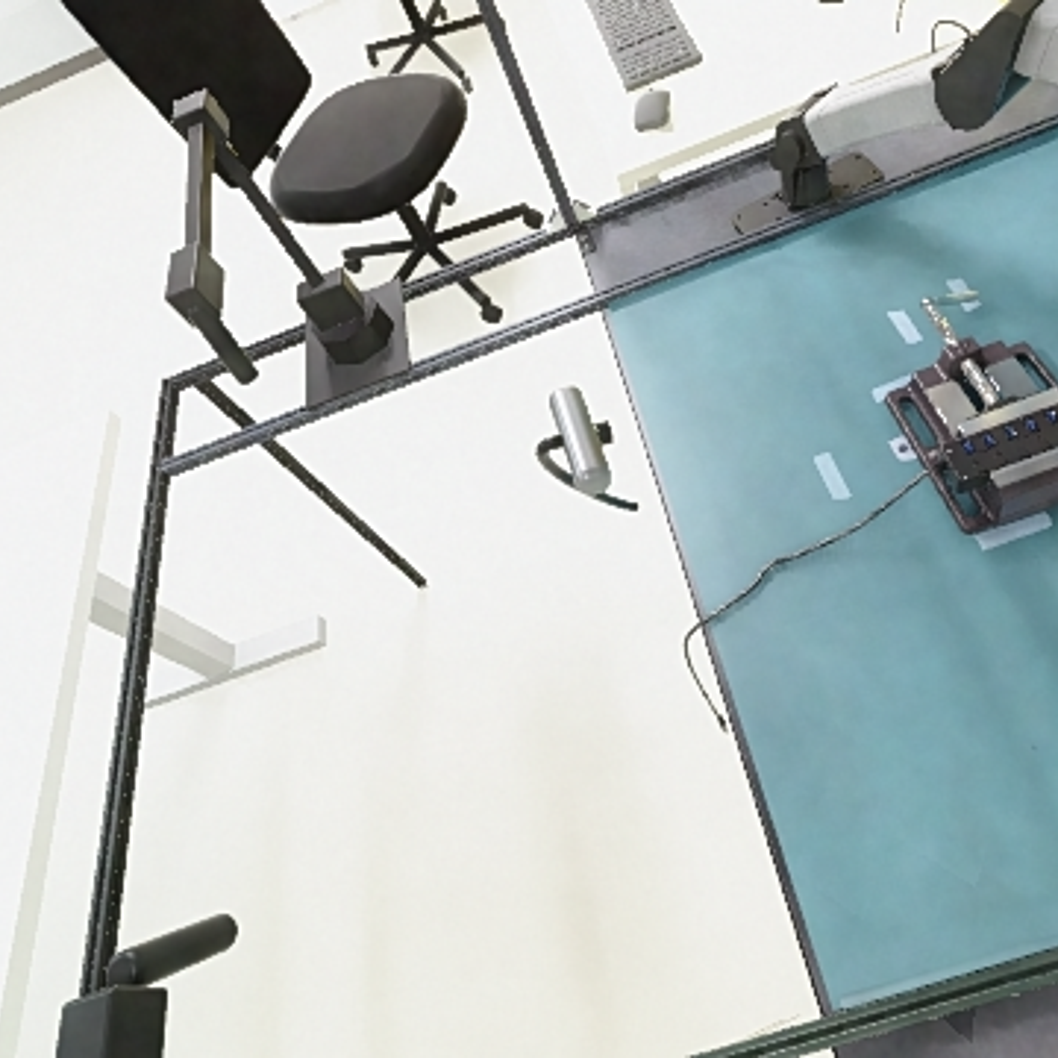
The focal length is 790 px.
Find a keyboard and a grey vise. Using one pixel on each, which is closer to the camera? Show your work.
Keyboard: pixel (659, 51), depth: about 132.5 cm
Grey vise: pixel (997, 362), depth: about 83.5 cm
Compare the depths: 83.5 < 132.5
Answer: grey vise
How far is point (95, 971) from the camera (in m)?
0.767
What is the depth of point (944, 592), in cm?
75.7
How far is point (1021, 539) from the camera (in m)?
0.764
